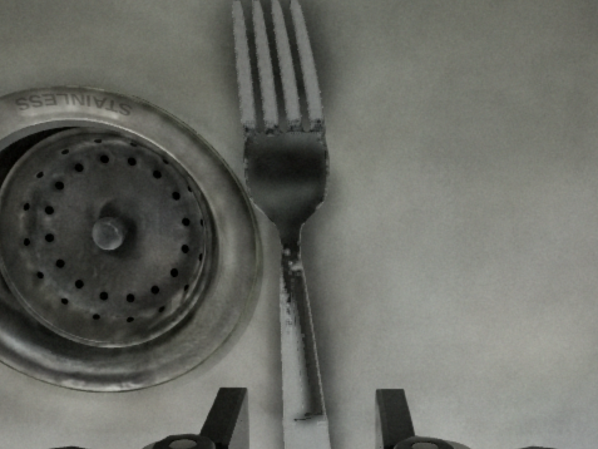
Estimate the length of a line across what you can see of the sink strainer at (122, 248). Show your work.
Physical span ≈ 7.9 cm
Edges: (1, 187), (202, 288)
Apparent span = √((202 − 1)² + (288 − 187)²) = 225 px
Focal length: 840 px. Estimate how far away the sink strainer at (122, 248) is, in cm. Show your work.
Distance from the camera = focal length × physical span ÷ apparent span = 840 × 7.9 ÷ 225 = 29.5 cm
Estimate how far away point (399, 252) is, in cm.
28.1
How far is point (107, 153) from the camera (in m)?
0.31
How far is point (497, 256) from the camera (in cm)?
28.0
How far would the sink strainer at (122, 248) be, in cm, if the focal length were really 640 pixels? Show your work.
Distance from the camera = focal length × physical span ÷ apparent span = 640 × 7.9 ÷ 225 = 22.5 cm
